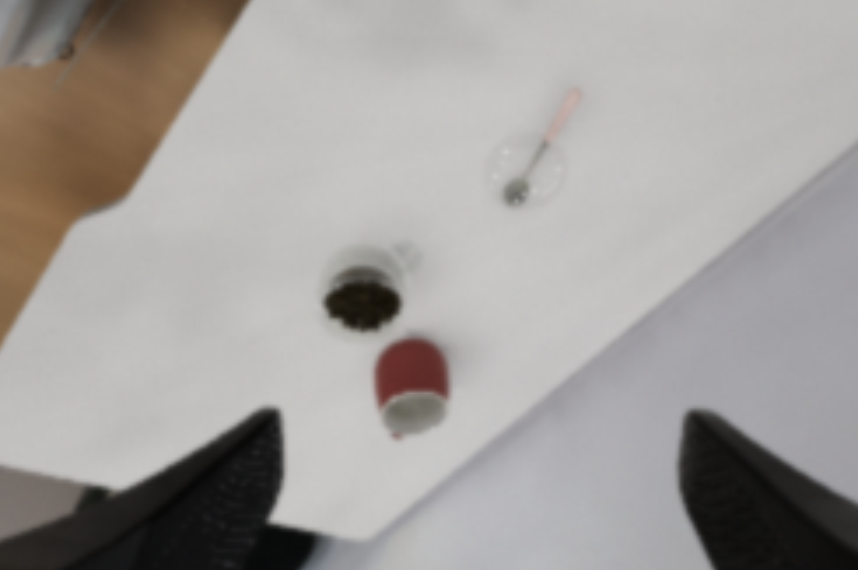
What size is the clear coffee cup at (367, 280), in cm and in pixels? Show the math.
True span: about 11.1 cm
Opposite edges: (367, 241), (367, 345)
Apparent span = 345 - 241 = 104 px
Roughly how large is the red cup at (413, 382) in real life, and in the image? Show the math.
True span: about 12.0 cm
Opposite edges: (413, 339), (413, 436)
Apparent span = 436 - 339 = 97 px
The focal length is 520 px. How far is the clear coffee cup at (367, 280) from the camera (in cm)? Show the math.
Distance = focal length * true span / apparent span = 520 * 11.1 / 104 = 55.5 cm
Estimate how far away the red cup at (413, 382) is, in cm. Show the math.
Distance = focal length * true span / apparent span = 520 * 12.0 / 97 = 64.3 cm
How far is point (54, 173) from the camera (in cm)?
117.5
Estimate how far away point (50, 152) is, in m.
1.147
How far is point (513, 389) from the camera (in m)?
0.759
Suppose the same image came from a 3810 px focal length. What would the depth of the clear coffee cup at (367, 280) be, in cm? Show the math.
Distance = focal length * true span / apparent span = 3810 * 11.1 / 104 = 406.6 cm
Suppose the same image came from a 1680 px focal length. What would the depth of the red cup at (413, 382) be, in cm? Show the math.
Distance = focal length * true span / apparent span = 1680 * 12.0 / 97 = 207.8 cm
